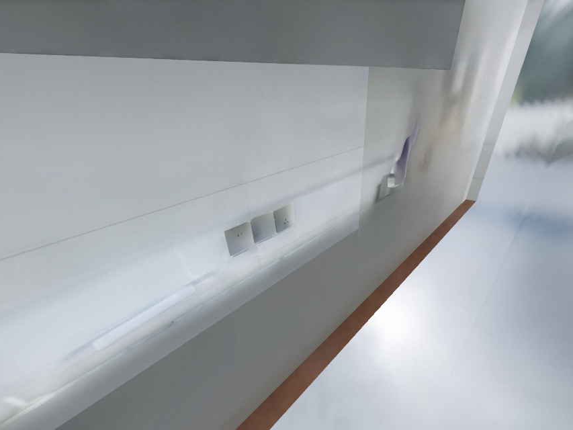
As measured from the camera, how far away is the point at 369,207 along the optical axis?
3.514 ft

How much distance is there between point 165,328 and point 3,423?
0.304 meters

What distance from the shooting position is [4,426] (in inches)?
14.61

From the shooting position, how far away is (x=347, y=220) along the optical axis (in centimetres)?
97.3

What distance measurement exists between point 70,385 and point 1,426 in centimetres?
10.4

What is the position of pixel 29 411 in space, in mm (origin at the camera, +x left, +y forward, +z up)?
(531, 390, -413)

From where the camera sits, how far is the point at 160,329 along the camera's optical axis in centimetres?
53.3

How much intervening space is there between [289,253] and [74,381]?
2.131 ft

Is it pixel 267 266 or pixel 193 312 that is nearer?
pixel 193 312

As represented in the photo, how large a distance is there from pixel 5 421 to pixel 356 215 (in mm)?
1191

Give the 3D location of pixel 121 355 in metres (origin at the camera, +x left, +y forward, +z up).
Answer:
(0.409, 0.479, -0.356)

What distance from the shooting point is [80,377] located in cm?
44.1

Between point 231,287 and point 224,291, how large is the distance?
26mm

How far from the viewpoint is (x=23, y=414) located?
385mm

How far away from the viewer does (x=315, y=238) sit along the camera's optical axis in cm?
85.6

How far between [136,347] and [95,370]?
83 millimetres

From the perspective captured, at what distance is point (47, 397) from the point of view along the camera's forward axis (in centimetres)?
41.0

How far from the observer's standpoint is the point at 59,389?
16.60 inches

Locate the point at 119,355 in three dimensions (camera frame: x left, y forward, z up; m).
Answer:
(0.414, 0.479, -0.357)
